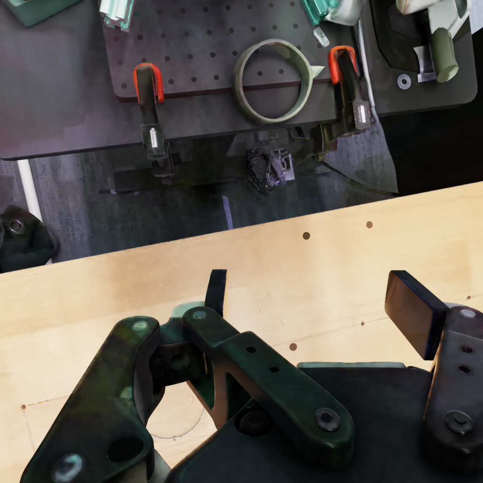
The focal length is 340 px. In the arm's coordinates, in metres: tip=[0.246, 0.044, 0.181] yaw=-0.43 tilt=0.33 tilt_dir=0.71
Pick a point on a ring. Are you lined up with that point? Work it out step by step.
Ring: at (273, 44)
Going straight down, the gripper lands at: (238, 254)
Offset right in the image ≈ 0.035 m
Offset up in the image ≈ 0.229 m
Image right, in the arm's axes = (cos(yaw), sin(yaw)) = (cos(-0.43), sin(-0.43)) = (0.909, -0.417)
Image up, in the arm's axes = (-sin(yaw), cos(yaw)) = (0.417, 0.909)
Move = offset right * image right + offset up * image up = 0.035 * (0.909, -0.417) + 0.229 * (0.417, 0.909) = (0.127, 0.194) m
New position = tip + move = (0.246, 0.044) + (0.127, 0.194) = (0.373, 0.238) m
Length of the move = sqrt(0.127^2 + 0.194^2) = 0.232 m
Lined up (within 0.02 m)? 0.232 >= 0.02, so no
